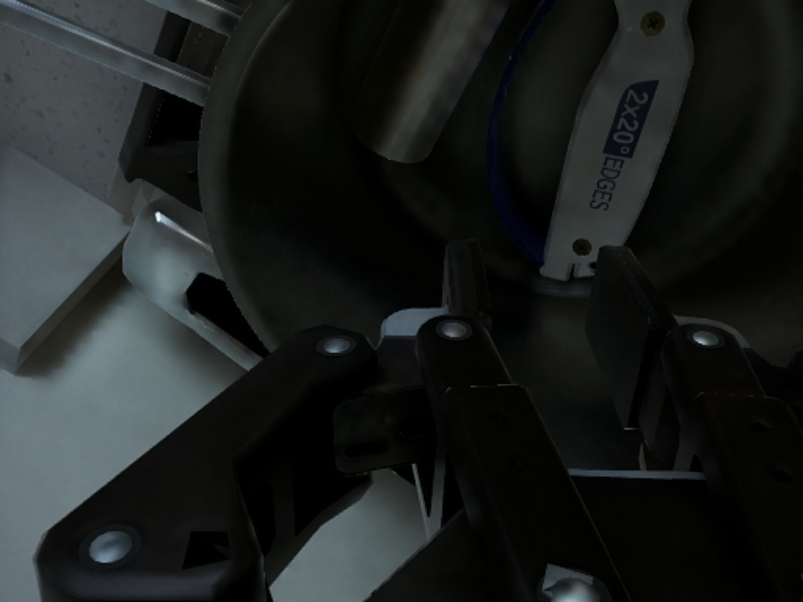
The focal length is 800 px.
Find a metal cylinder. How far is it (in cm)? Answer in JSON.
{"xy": [405, 130], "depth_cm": 26.4}
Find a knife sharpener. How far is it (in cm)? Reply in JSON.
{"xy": [609, 113], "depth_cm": 26.0}
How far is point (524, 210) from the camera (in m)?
0.307
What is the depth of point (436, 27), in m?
0.239
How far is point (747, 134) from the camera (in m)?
0.268
